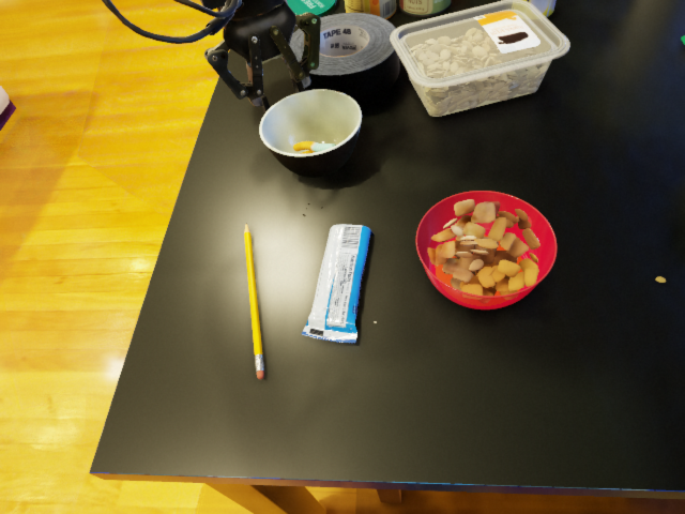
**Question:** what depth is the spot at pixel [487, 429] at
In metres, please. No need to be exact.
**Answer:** 0.38

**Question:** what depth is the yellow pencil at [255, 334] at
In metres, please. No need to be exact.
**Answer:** 0.44

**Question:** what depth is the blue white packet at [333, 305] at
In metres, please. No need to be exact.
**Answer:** 0.44

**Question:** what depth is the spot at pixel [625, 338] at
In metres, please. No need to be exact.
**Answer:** 0.40

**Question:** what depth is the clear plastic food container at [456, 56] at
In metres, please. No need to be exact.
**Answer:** 0.57

